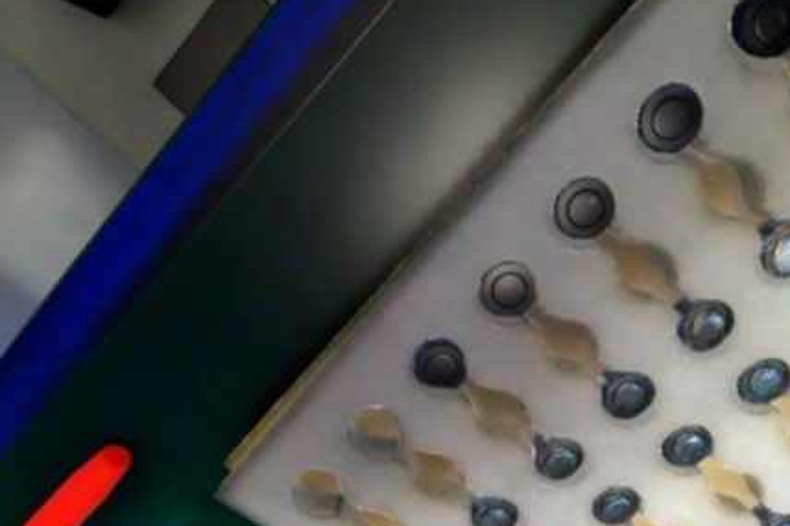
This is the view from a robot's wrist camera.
Depth of the small dark round disc at pixel [436, 362] from the viewer?
a) 21 centimeters
b) 10 centimeters
-> b
Please tell me the depth of the dark grey disc at pixel [517, 296] as seen from the camera.
a) 9 centimeters
b) 6 centimeters
-> a
